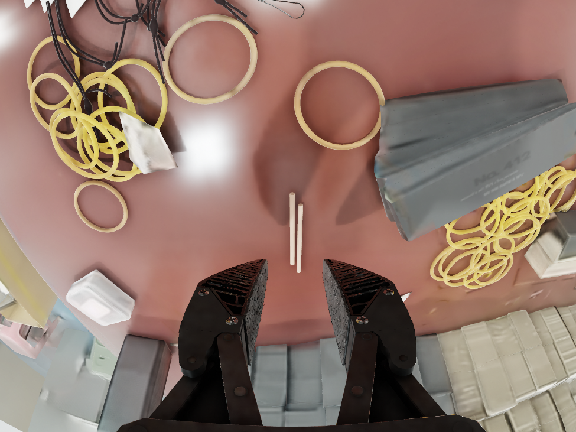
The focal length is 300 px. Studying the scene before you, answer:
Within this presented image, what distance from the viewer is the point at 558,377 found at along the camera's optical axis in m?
0.209

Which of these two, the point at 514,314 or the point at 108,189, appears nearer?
the point at 108,189

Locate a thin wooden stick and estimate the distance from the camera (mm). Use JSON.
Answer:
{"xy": [300, 215], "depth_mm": 184}

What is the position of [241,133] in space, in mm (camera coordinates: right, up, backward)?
(-25, 44, -155)

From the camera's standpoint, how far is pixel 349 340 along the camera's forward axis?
4.29 inches

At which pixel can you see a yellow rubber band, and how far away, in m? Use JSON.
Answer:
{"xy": [164, 102], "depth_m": 0.140}

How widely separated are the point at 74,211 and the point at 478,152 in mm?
264

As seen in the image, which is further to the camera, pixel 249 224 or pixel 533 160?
pixel 249 224

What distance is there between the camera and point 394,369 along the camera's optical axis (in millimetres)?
82

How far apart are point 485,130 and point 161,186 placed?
0.189 meters

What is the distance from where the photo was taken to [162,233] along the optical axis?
0.199 meters

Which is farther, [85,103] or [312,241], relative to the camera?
[312,241]

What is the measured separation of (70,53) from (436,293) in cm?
32.6

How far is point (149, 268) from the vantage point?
0.223 m

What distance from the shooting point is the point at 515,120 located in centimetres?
12.2

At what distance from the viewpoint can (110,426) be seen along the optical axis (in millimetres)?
209

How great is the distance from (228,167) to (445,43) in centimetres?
13.7

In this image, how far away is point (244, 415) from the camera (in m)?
0.066

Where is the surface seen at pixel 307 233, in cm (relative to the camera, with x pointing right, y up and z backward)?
(1.3, -1.2, -19.8)

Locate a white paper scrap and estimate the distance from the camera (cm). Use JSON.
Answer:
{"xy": [148, 143], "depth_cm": 14.3}
